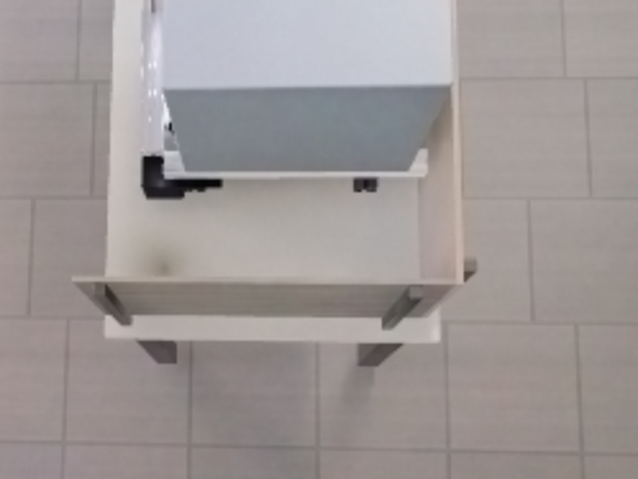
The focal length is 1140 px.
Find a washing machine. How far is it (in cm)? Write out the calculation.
Position in the image: (219, 75)
Edges: (161, 76), (452, 76)
Apparent size = 452 - 161 = 291 px
True size: about 37.5 cm
Depth = focal length * true size / apparent size = 1140 * 37.5 / 291 = 146.9 cm
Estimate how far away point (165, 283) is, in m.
1.649
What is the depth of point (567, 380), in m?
2.685
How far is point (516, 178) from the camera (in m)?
2.783
